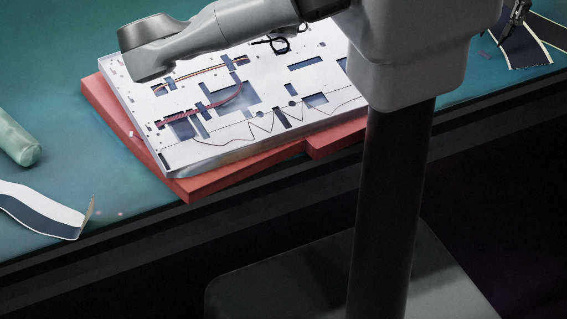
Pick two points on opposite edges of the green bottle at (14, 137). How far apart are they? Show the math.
Actual size ≈ 6.0 cm
Edges: (3, 150), (23, 128)
Size in the image = √((23 - 3)² + (150 - 128)²) = 30 px
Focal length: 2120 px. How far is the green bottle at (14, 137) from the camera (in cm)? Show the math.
Depth = focal length × actual size / size in the image = 2120 × 6.0 / 30 = 424.0 cm
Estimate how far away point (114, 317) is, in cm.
499.4
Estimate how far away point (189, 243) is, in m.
4.911
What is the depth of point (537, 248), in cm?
522.9
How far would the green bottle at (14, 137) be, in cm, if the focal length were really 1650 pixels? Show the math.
Depth = focal length × actual size / size in the image = 1650 × 6.0 / 30 = 330.0 cm
